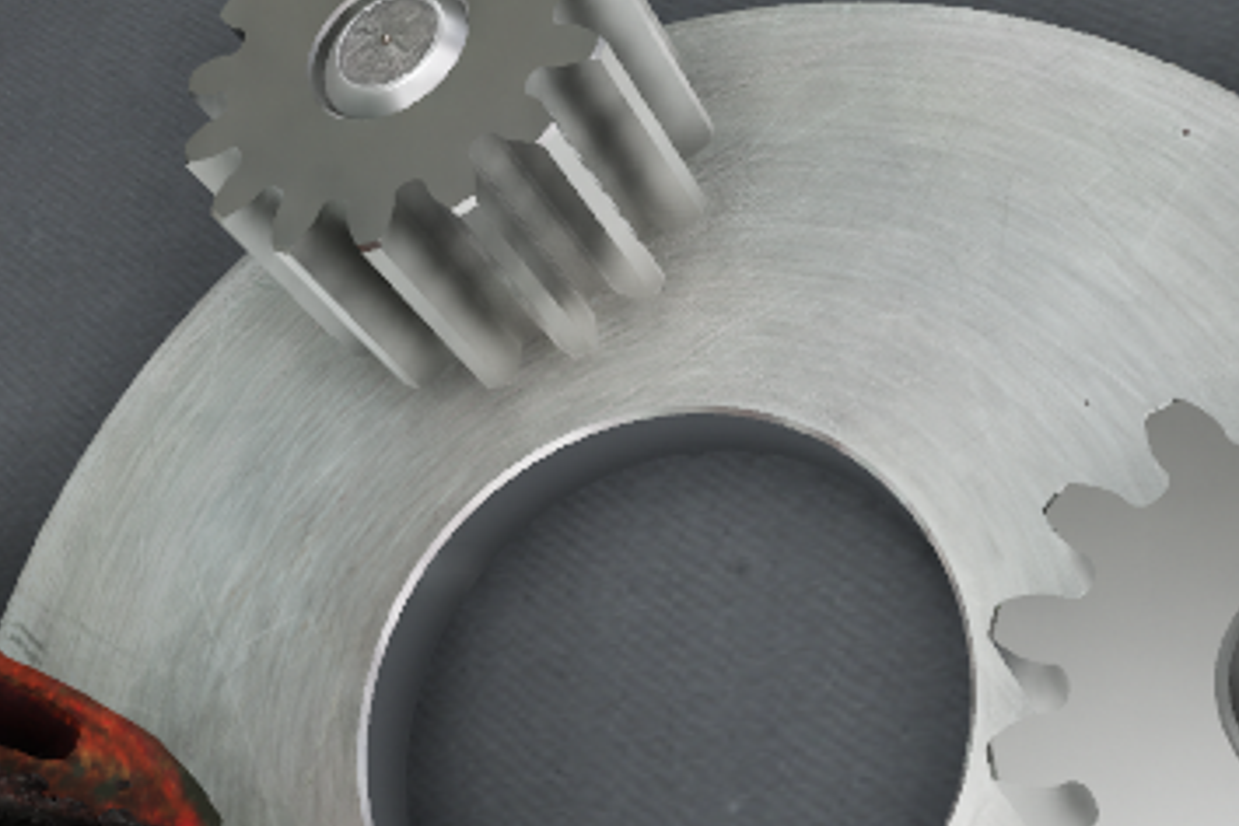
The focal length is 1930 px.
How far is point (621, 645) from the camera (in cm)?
16.5
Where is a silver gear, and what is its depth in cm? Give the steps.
Pixel: (474, 190)
Opposite edges: (252, 252), (654, 11)
Size in pixels = √((654 - 252)² + (252 - 11)²) = 469 px
Physical size ≈ 4.1 cm
Depth = focal length · physical size / size in pixels = 1930 · 4.1 / 469 = 16.9 cm
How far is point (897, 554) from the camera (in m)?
0.158
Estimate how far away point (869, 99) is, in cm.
17.3
